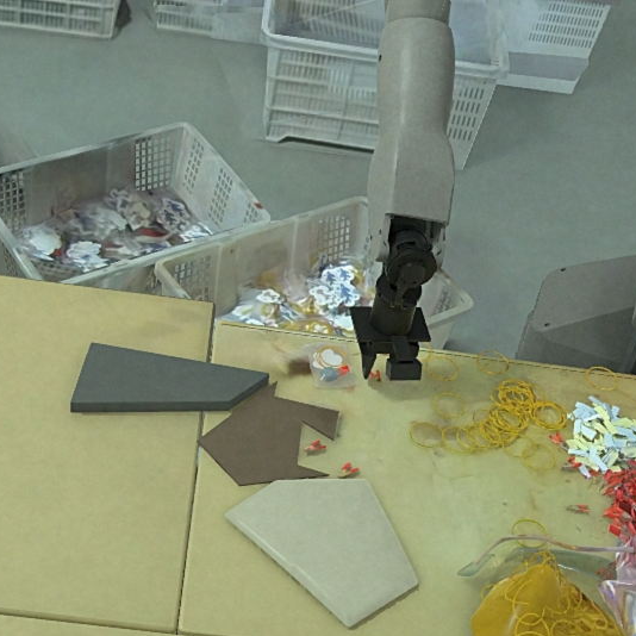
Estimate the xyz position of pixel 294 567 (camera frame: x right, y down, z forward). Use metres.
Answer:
(-0.029, 0.304, 1.709)

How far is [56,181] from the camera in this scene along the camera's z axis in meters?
2.694

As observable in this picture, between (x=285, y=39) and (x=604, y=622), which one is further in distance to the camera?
(x=285, y=39)

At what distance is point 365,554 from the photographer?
5.689 ft

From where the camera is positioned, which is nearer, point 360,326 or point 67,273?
point 360,326

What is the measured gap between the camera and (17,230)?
270.4cm

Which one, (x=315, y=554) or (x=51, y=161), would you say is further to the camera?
(x=51, y=161)

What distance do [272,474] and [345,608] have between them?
0.224 meters

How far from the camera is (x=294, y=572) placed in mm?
1706

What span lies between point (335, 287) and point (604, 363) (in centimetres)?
53.7

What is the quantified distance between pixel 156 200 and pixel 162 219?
0.074 m

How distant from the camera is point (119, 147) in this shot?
2731 millimetres

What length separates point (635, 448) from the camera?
1940mm

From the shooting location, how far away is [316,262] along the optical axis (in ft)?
8.864

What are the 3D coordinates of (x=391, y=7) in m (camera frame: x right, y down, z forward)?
(0.099, -0.419, 1.878)

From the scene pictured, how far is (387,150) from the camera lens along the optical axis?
1823mm

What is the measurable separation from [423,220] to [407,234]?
0.233ft

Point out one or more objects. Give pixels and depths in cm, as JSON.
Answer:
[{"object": "brown card", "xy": [244, 438], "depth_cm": 186.1}, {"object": "white basket", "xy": [51, 194], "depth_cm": 270.5}]
